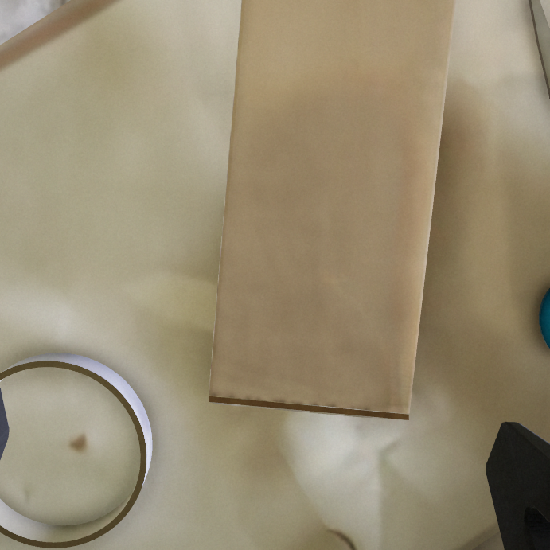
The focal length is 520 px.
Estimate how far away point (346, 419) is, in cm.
22.4
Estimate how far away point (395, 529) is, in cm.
22.7
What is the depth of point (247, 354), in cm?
15.9
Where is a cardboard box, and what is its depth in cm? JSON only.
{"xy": [311, 209], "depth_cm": 15.6}
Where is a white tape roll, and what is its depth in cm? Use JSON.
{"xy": [25, 530], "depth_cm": 22.1}
